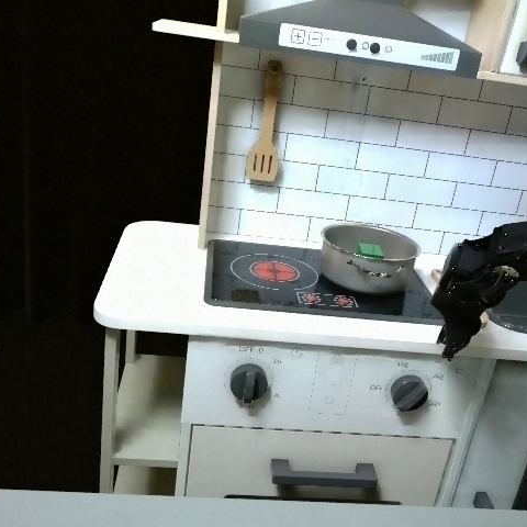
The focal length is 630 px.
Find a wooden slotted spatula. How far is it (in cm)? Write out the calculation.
Pixel: (265, 142)
Endpoints: (260, 179), (275, 59)
Apparent size = √((275 - 260)² + (179 - 59)²) = 121 px
Actual size ≈ 15.2 cm
Depth = focal length × actual size / apparent size = 630 × 15.2 / 121 = 79.1 cm
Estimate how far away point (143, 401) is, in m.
0.808
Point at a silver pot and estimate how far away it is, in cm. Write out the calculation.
Pixel: (383, 279)
Endpoints: (321, 252), (413, 267)
Apparent size = √((413 - 321)² + (267 - 252)²) = 93 px
Actual size ≈ 10.9 cm
Depth = focal length × actual size / apparent size = 630 × 10.9 / 93 = 73.8 cm
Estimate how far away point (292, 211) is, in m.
0.876
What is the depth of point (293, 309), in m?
0.680
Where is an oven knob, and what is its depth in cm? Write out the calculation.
Pixel: (414, 391)
Endpoints: (401, 376), (417, 408)
Apparent size = √((417 - 401)² + (408 - 376)²) = 36 px
Actual size ≈ 4.1 cm
Depth = focal length × actual size / apparent size = 630 × 4.1 / 36 = 71.8 cm
